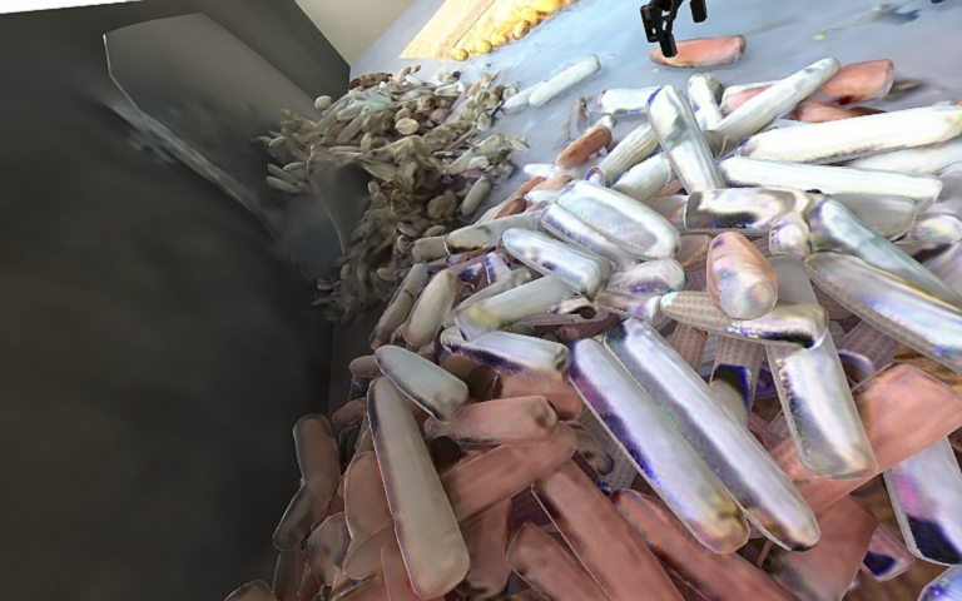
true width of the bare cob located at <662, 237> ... 0.048 m
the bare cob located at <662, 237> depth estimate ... 0.336 m
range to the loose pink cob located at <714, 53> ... 0.656 m
